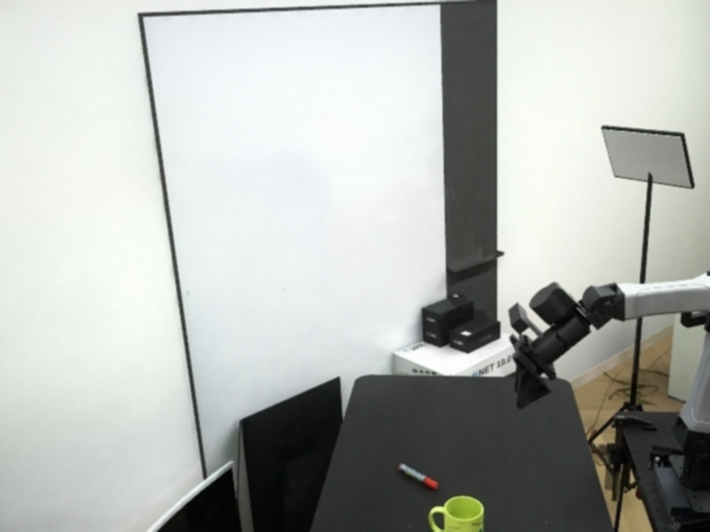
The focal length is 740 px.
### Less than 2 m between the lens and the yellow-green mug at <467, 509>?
yes

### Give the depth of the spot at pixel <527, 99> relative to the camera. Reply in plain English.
It's 3.15 m away.

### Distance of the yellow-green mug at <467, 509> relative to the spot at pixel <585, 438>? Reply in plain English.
Estimated: 0.53 m.

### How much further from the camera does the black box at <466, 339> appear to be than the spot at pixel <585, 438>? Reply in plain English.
Around 0.81 m deeper.

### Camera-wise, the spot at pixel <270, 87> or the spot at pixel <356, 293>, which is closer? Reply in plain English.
Closer: the spot at pixel <270, 87>

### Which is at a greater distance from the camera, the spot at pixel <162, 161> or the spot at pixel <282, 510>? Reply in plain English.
That's the spot at pixel <282, 510>.

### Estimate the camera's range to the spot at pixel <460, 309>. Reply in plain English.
It's about 2.97 m away.

